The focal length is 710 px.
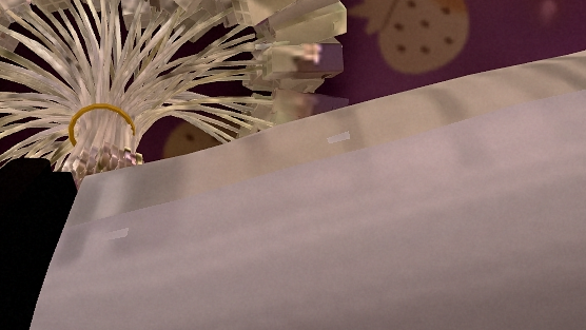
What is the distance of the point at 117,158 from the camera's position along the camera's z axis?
16.4cm

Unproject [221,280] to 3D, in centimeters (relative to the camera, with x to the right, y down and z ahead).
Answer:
(-0.5, 0.8, 5.0)

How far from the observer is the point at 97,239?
5.6 cm

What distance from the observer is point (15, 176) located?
0.218ft

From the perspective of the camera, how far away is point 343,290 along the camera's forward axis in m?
0.049

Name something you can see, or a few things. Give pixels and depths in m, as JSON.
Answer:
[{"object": "rolled white paper", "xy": [286, 253], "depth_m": 0.050}]

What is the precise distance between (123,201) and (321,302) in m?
0.020

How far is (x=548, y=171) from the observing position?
0.050 m

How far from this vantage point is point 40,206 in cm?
6.2

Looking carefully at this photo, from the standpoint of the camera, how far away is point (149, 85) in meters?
0.218

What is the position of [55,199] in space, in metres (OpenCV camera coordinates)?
(-0.021, 0.003, 0.065)

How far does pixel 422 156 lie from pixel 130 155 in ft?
0.410

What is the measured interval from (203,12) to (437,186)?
0.690ft

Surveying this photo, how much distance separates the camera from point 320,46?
253mm
